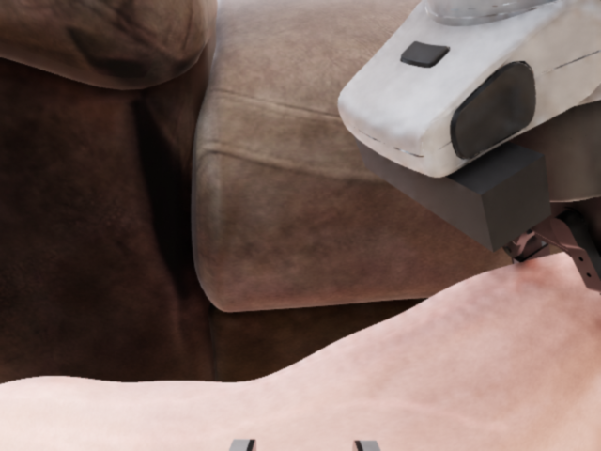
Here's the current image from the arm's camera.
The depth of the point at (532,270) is 271 mm.
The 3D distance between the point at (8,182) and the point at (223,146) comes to 151 mm.
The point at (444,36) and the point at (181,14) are 167 mm apart.
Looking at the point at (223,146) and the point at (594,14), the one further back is the point at (223,146).
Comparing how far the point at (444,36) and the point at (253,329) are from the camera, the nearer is the point at (444,36).
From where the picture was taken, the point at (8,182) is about 318 mm away.
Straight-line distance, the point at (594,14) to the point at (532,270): 168 mm.
